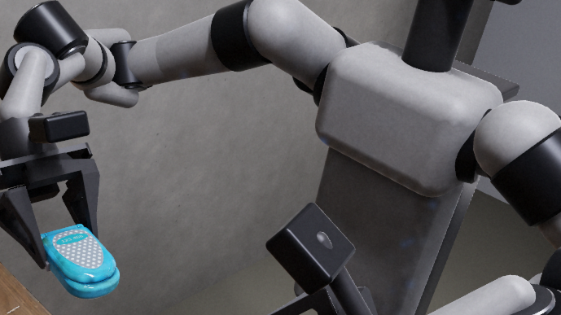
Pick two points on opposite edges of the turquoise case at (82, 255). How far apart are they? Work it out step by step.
Physical span: about 5.5 cm
Endpoints: (58, 281), (98, 240)
Span in pixels = sqrt((98 - 58)^2 + (281 - 240)^2) = 57 px
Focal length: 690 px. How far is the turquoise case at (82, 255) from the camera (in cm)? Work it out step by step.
Depth = focal length * physical span / span in pixels = 690 * 5.5 / 57 = 66.6 cm
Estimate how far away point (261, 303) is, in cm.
236.8
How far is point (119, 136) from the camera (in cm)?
175.4
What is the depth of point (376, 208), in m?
0.900
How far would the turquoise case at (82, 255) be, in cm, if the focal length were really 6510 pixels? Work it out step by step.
Depth = focal length * physical span / span in pixels = 6510 * 5.5 / 57 = 628.2 cm
